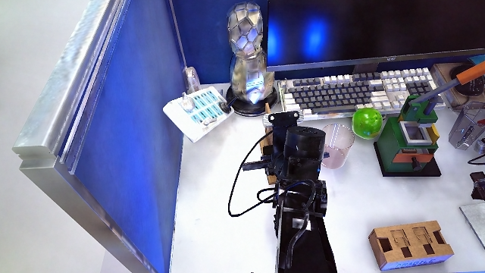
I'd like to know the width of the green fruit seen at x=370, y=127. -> 6.9 cm.
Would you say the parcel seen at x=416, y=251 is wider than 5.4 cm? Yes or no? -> Yes.
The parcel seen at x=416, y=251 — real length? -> 13.7 cm.
